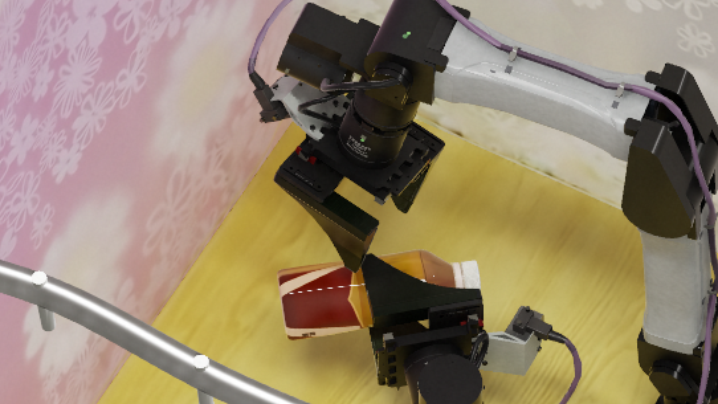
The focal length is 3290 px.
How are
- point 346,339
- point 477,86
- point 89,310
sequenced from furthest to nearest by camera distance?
point 346,339, point 477,86, point 89,310

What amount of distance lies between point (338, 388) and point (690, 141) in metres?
0.552

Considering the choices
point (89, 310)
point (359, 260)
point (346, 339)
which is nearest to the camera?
point (89, 310)

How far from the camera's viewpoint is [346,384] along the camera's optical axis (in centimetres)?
316.5

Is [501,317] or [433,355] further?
[501,317]

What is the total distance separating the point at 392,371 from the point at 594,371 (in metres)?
0.245

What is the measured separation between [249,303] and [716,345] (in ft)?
1.568

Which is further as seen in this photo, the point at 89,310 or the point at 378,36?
the point at 378,36

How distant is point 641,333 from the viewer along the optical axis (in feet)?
9.832

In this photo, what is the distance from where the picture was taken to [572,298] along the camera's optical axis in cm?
321.2

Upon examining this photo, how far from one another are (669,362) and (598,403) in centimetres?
16.6

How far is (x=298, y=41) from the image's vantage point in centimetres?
284.0

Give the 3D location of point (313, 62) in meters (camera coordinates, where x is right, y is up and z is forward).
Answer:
(-0.040, 0.121, 2.850)

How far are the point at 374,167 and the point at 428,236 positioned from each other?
350 millimetres

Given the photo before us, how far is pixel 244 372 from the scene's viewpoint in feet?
10.418

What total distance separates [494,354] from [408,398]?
0.167 metres

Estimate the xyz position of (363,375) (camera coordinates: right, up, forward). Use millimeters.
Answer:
(4, -167, 3170)

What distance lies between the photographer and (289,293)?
9.890ft

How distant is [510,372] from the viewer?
9.969ft

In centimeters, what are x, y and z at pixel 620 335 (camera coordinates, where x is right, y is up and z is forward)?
(25.3, -13.0, 318.7)

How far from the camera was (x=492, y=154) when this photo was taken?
3.309 metres

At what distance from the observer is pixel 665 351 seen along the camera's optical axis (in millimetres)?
2990

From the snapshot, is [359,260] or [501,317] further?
[501,317]
